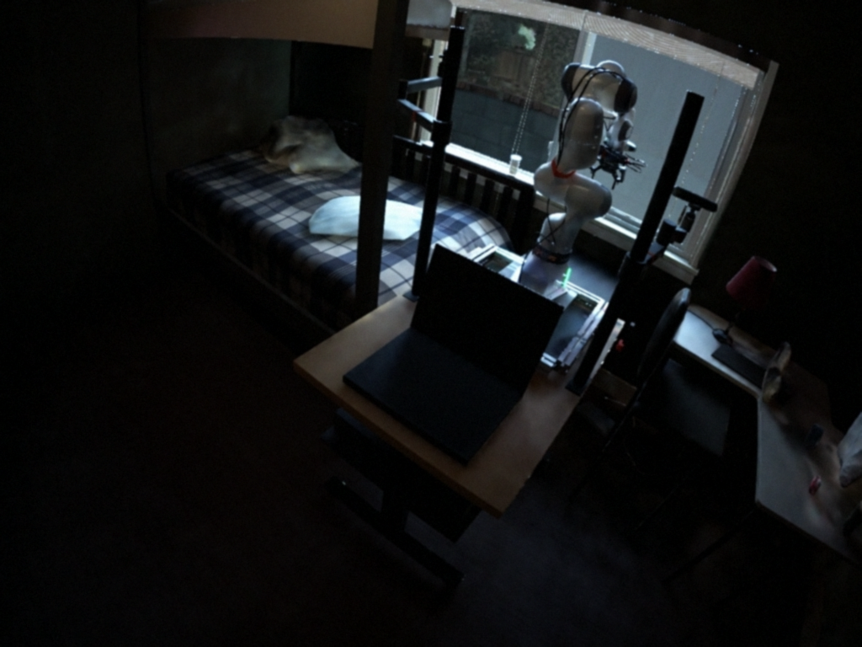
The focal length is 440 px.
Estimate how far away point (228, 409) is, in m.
1.852
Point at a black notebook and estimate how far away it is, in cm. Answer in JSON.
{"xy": [724, 355], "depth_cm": 144.7}
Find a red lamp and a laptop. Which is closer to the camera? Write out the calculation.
Red lamp: pixel (754, 280), depth ≈ 133.6 cm
Laptop: pixel (473, 388), depth ≈ 106.4 cm
Comparison: 106.4 < 133.6
Closer to the camera: laptop
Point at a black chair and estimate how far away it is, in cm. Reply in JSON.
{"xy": [660, 402], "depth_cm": 134.2}
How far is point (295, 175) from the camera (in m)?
2.205
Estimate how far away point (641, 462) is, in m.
1.927
